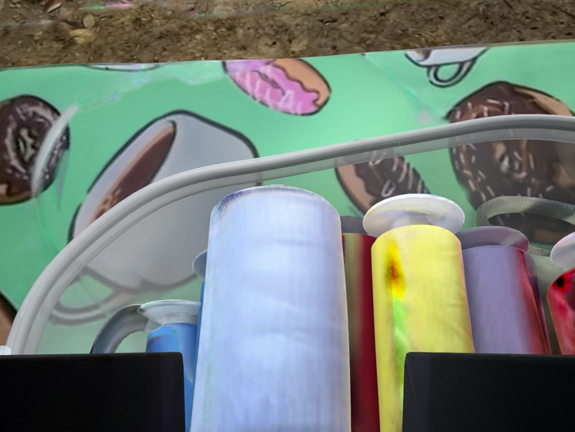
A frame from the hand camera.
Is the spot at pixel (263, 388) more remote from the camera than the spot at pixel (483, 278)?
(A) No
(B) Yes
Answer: (A) No
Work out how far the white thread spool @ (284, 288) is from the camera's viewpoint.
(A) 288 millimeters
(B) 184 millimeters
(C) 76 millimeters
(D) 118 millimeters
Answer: (D) 118 millimeters
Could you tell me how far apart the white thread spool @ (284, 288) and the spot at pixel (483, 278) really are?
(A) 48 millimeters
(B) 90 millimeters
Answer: (A) 48 millimeters
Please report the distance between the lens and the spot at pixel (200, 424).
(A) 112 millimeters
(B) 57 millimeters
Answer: (A) 112 millimeters
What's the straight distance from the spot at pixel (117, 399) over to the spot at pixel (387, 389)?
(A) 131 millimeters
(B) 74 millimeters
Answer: (B) 74 millimeters
